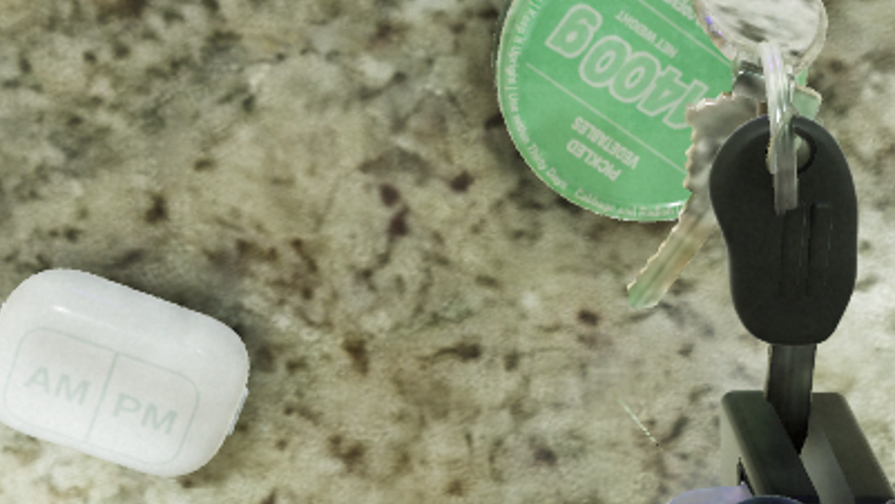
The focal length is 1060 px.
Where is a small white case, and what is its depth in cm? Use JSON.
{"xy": [128, 371], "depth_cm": 25.2}
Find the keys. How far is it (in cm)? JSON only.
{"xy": [786, 284], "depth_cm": 14.7}
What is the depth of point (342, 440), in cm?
28.8
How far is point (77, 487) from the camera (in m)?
0.289
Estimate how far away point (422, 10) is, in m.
0.247
